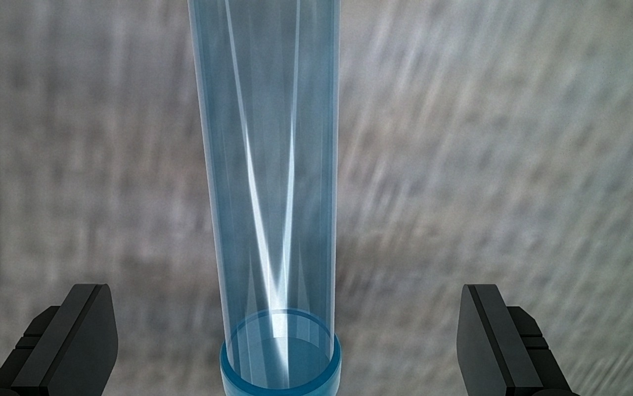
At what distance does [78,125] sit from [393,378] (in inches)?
4.96

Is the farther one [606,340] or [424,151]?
[606,340]

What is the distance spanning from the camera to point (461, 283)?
0.190m

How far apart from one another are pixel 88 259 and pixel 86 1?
67 millimetres

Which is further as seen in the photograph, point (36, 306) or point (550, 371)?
point (36, 306)

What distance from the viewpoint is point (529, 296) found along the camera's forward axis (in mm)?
197

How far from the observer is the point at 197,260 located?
172mm

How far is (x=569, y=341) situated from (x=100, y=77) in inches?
6.49

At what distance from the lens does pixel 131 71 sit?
14.1 centimetres

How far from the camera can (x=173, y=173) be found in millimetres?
156

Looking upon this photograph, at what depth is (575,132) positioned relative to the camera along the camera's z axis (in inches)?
6.54

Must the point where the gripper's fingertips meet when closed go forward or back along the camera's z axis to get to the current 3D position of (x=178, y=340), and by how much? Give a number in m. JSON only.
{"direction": "forward", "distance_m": 0.028}

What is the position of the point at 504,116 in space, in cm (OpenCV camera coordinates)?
(4.7, -2.0, 16.0)

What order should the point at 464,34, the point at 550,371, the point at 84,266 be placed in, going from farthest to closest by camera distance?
the point at 84,266
the point at 464,34
the point at 550,371

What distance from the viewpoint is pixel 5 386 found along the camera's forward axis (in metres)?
0.122

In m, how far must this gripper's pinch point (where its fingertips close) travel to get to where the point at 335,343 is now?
0.020

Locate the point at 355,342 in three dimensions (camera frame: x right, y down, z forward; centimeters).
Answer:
(1.2, 4.4, 19.8)

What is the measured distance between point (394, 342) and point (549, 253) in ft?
0.175

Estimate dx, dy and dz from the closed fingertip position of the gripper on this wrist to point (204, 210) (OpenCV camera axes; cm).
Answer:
(-2.1, -2.3, 0.4)

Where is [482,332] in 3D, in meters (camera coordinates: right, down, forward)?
(0.034, 0.028, 0.133)

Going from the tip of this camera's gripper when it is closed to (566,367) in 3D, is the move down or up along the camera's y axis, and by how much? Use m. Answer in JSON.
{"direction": "down", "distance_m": 0.031}

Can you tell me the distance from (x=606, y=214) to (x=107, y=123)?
5.36 inches

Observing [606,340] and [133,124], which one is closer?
[133,124]

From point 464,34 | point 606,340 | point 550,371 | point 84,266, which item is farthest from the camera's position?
point 606,340

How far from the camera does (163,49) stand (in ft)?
0.455

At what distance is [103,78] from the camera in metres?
0.141

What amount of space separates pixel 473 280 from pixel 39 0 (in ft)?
0.440
